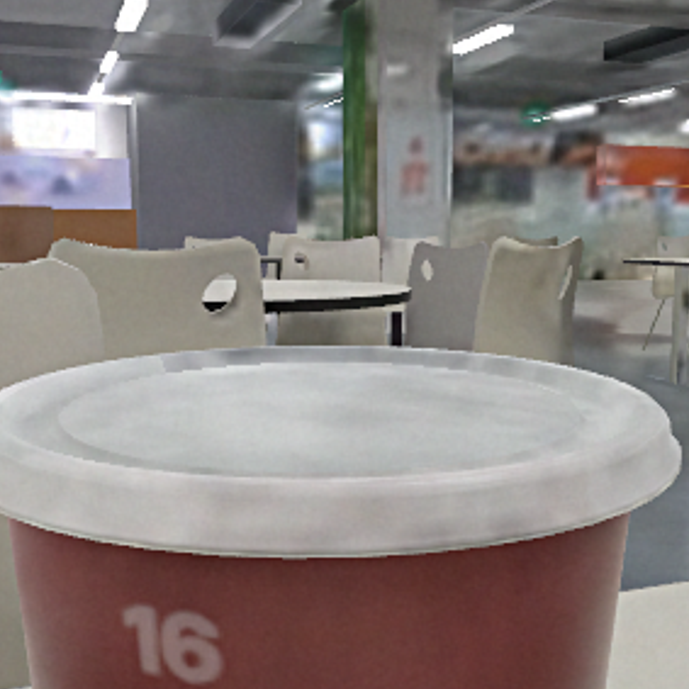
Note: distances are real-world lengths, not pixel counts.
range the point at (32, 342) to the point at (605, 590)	53.3 centimeters
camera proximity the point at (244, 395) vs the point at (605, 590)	the point at (605, 590)
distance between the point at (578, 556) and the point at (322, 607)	2.8 centimeters
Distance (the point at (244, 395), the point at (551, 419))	4.2 centimeters
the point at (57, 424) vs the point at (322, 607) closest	the point at (322, 607)
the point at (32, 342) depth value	58.2 centimeters
